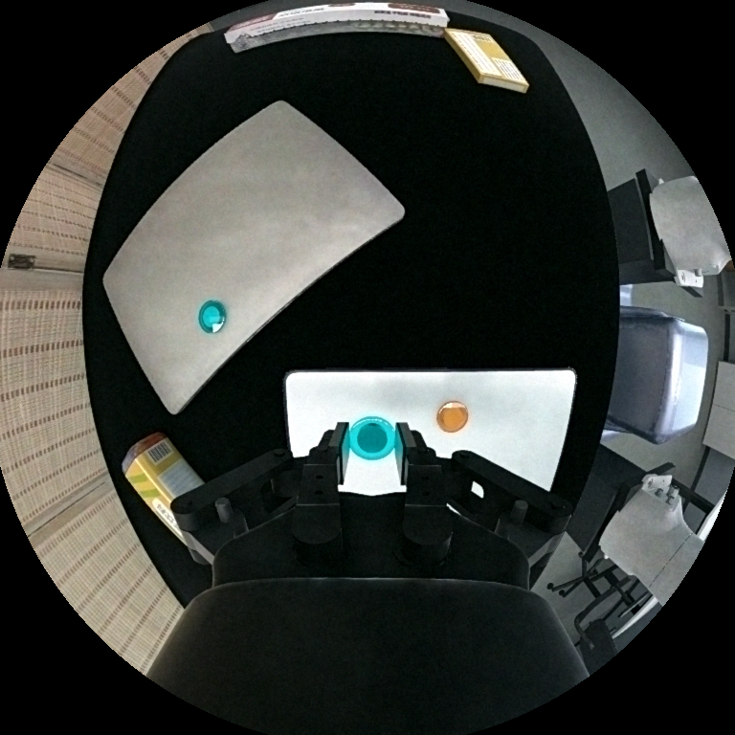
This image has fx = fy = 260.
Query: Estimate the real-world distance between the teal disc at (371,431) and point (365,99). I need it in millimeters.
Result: 329
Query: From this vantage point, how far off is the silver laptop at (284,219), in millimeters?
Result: 192
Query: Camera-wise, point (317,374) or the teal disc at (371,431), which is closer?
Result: teal disc at (371,431)
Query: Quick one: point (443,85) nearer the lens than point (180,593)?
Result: yes
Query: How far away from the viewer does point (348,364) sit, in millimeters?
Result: 223
